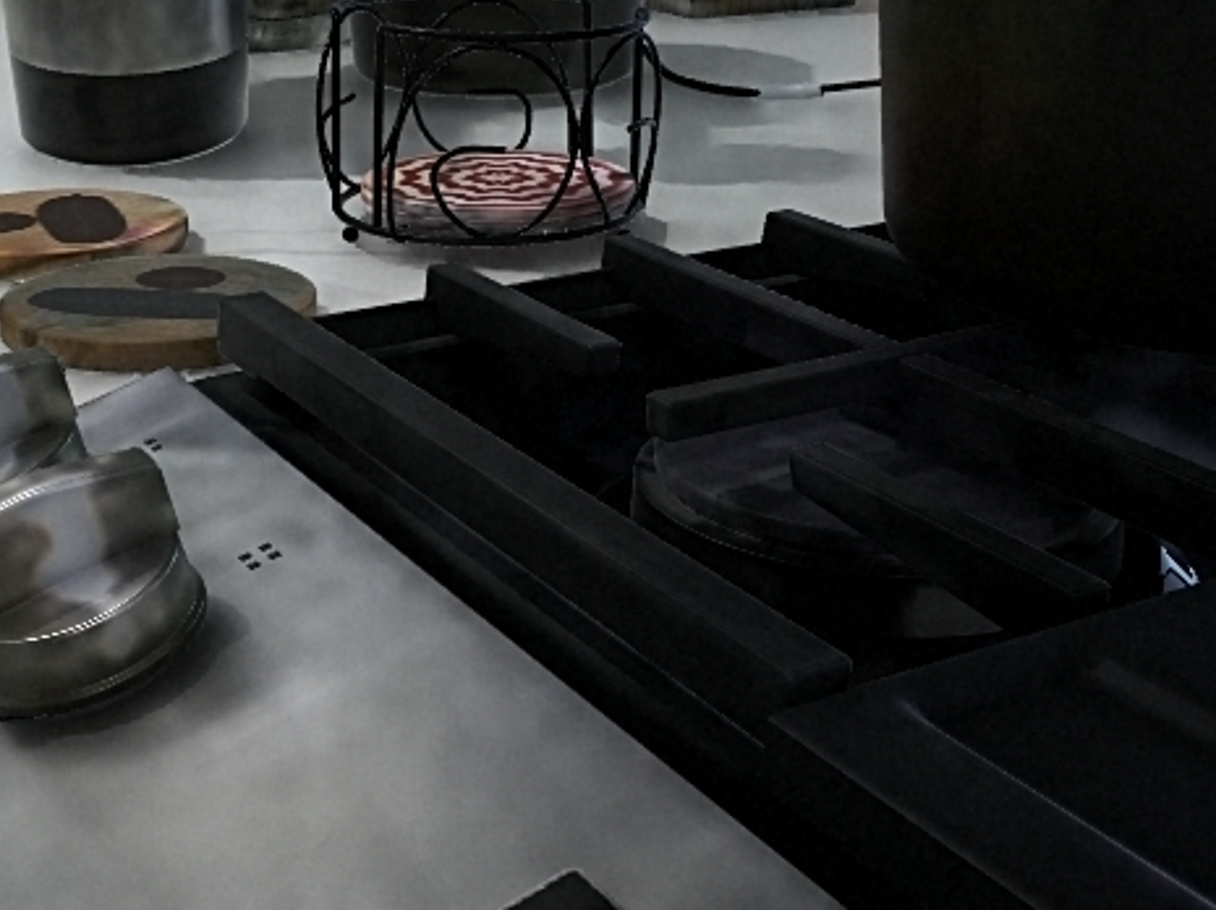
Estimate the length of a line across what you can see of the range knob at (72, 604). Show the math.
Actual size ≈ 4.8 cm
Edge pixels: (25, 473), (107, 697)
Size in pixels = √((107 - 25)² + (697 - 473)²) = 239 px
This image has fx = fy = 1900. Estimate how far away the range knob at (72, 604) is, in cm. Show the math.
Distance = focal length · actual size / size in pixels = 1900 · 4.8 / 239 = 38.2 cm
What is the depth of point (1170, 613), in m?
0.34
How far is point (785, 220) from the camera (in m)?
0.59
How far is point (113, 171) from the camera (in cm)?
80.7
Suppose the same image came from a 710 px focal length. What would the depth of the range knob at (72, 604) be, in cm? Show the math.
Distance = focal length · actual size / size in pixels = 710 · 4.8 / 239 = 14.3 cm
